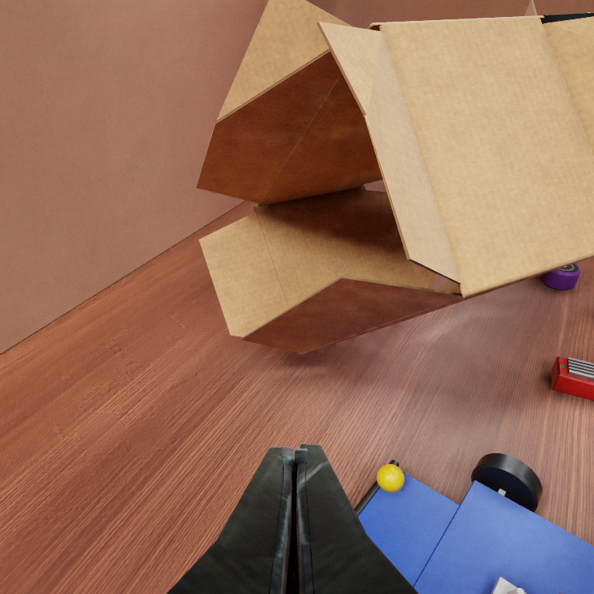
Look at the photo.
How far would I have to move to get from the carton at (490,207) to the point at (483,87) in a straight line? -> roughly 6.8 centimeters
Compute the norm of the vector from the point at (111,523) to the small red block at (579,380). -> I get 43.2 centimeters.
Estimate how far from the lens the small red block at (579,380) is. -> Estimated at 48.2 centimeters.
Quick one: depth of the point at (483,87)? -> It's 26.8 centimeters away.
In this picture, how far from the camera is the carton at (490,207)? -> Its depth is about 25.4 centimeters.
